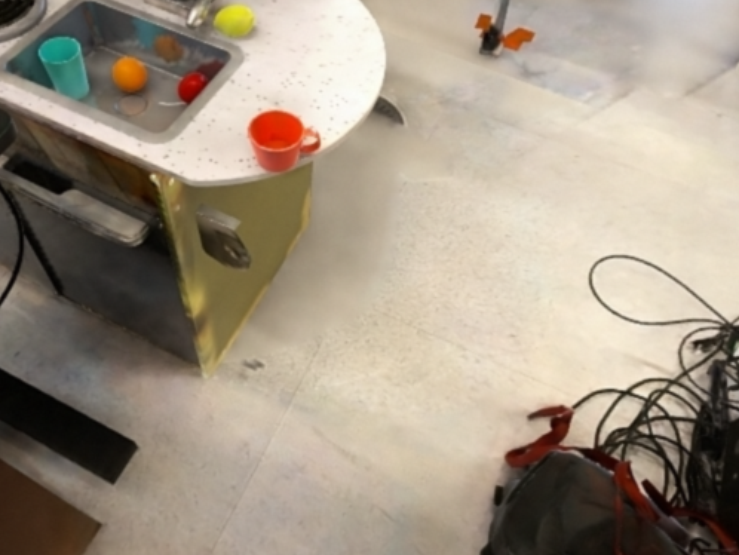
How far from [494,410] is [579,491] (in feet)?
1.207

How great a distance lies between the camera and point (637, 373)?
1231 millimetres

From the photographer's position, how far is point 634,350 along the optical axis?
125.5 centimetres

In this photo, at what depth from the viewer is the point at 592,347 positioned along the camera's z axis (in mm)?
1248

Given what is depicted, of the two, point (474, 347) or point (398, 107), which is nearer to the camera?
point (474, 347)

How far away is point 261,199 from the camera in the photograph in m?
0.989

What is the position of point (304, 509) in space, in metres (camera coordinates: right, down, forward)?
(-0.104, 0.362, 1.036)

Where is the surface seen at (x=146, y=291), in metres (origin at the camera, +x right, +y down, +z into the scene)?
(-0.336, 0.020, 0.946)

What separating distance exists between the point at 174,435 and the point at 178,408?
0.149 ft

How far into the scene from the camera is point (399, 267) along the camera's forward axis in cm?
129.2

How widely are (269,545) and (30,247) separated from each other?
23.71 inches

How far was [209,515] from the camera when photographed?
3.324ft

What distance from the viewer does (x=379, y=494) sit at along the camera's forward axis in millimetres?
1062

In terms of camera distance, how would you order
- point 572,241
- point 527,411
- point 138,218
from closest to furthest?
point 138,218, point 527,411, point 572,241

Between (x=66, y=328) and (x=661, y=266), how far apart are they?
1.176m

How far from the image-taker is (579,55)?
1707 millimetres

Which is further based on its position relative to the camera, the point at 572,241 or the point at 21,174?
the point at 572,241

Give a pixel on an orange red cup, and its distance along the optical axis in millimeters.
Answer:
(281, 128), 672 millimeters
